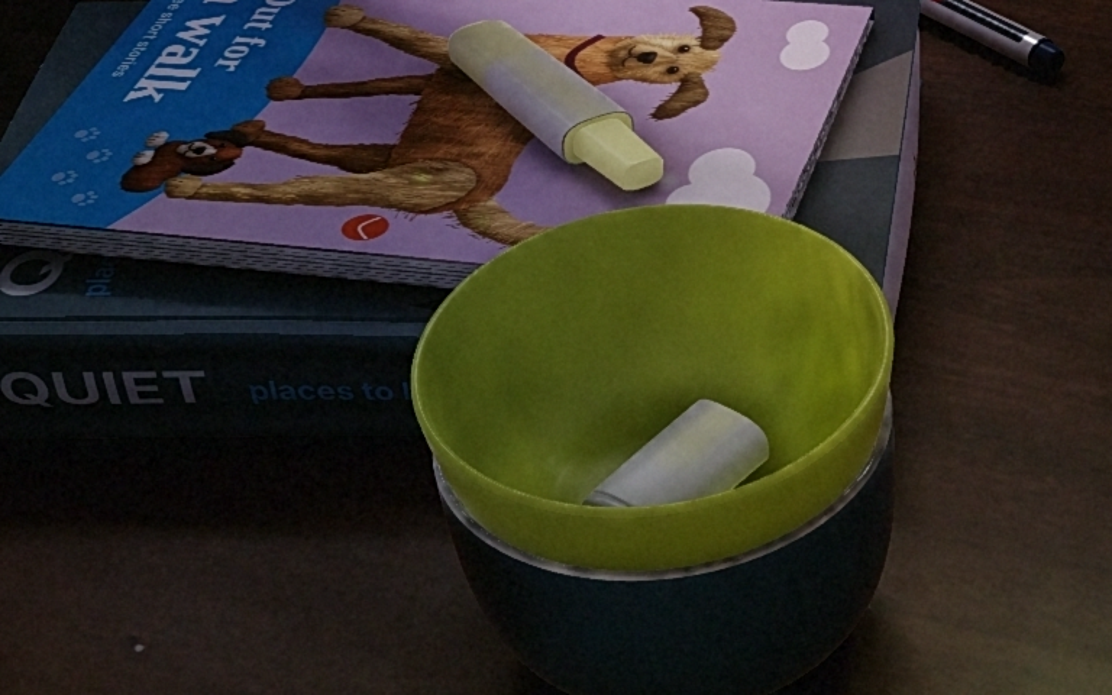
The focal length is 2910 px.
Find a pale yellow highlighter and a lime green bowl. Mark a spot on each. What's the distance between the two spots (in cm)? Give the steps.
Pale yellow highlighter: at (575, 102), depth ≈ 82.0 cm
Lime green bowl: at (497, 381), depth ≈ 72.0 cm
Difference across the image ≈ 8.0 cm
Depth difference = 82.0 − 72.0 = 10.0 cm
Straight-line distance = √(difference across the image² + depth difference²) = √(8.0² + 10.0²) = 12.8 cm
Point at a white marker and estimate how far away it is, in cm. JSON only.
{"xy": [988, 31], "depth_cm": 91.2}
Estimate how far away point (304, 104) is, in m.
0.860
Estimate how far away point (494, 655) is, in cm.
73.2
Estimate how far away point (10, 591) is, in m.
0.778
